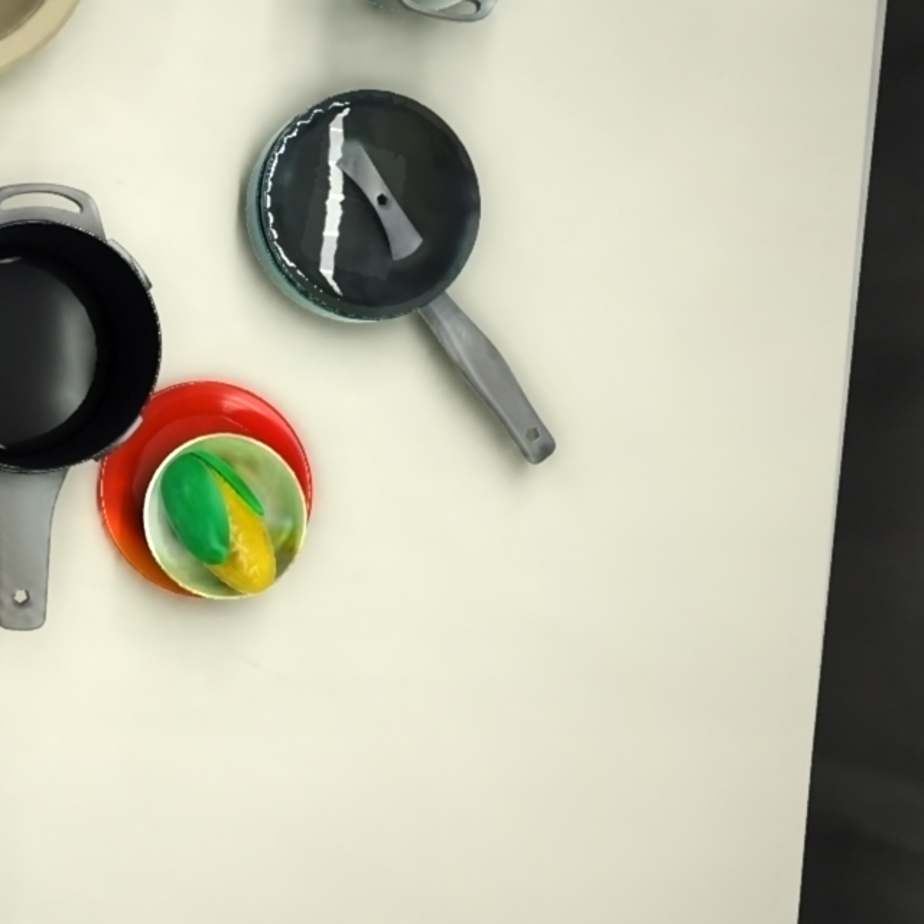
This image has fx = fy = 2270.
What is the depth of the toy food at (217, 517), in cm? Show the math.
Actual span: about 7.5 cm
Opposite edges: (174, 460), (269, 587)
Span in pixels = sqrt((269 - 174)^2 + (587 - 460)^2) = 159 px
Distance from the camera = focal length * actual span / span in pixels = 2270 * 7.5 / 159 = 107.1 cm
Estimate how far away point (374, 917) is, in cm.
113.9
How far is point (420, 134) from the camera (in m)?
1.112
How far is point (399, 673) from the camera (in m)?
1.144
